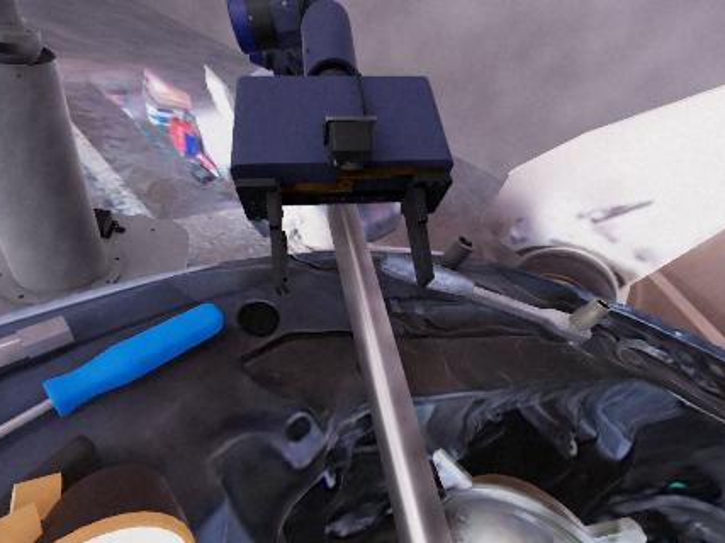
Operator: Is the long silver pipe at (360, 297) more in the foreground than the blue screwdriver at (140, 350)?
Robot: no
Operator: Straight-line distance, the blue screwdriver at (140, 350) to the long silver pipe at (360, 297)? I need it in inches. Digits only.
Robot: 6.2
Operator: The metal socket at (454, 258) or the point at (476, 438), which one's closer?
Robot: point at (476, 438)
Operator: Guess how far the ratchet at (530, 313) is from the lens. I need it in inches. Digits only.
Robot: 14.2
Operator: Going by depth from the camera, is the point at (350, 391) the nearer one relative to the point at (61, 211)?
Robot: yes
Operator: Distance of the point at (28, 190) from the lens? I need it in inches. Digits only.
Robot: 19.4
